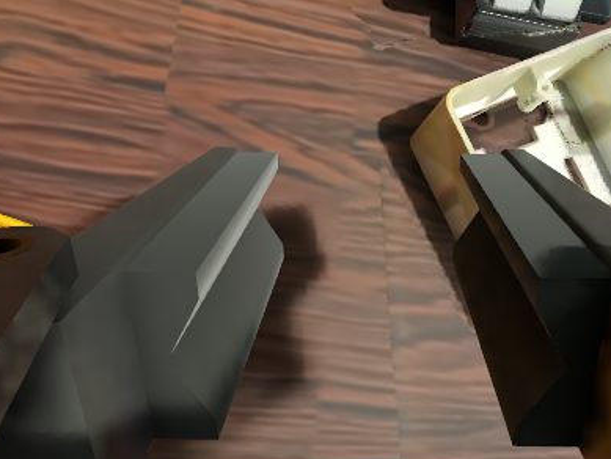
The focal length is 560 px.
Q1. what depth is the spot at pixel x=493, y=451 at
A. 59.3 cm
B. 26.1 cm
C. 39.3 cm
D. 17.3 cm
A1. D.

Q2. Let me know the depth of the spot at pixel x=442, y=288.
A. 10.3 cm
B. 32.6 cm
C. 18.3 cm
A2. C.

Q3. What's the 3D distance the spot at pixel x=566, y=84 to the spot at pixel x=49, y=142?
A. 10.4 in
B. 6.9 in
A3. B.

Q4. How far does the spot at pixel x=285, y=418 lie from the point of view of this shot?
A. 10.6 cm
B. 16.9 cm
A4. B.

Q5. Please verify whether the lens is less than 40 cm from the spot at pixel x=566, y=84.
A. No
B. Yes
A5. B.

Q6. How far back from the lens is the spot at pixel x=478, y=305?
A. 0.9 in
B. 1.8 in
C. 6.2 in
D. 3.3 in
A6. D.

